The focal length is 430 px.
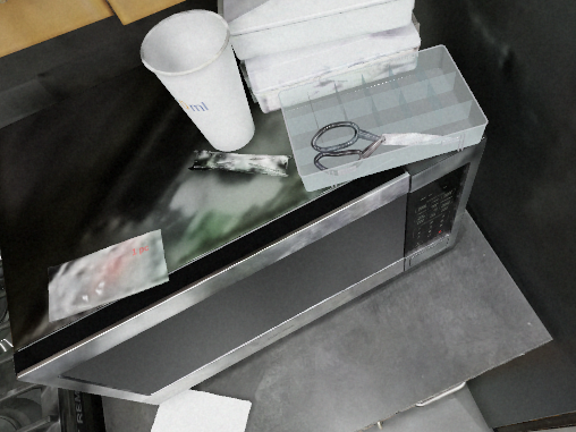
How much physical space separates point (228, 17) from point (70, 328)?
0.352 metres

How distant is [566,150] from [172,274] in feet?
1.436

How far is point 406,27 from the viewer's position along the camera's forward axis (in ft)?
1.573

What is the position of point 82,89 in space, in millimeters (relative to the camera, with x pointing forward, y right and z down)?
(731, -328, -205)

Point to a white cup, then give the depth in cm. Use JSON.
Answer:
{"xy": [205, 92], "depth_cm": 42.3}

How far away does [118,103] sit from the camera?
1.949 ft

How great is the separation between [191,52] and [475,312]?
1.820 ft

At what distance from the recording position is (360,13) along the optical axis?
0.441 m

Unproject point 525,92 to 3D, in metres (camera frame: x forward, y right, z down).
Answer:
(0.468, 0.273, -0.142)

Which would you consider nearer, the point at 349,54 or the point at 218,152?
the point at 349,54

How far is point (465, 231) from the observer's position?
2.387ft

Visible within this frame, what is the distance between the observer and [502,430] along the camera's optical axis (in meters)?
1.152

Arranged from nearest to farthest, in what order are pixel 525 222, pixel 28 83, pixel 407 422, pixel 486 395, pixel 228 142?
pixel 228 142 → pixel 525 222 → pixel 28 83 → pixel 486 395 → pixel 407 422

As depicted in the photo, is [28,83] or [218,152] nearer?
[218,152]

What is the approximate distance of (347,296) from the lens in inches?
26.37

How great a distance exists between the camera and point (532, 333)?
626 millimetres

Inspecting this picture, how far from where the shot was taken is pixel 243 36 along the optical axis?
45.9 centimetres

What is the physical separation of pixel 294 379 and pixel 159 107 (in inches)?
17.64
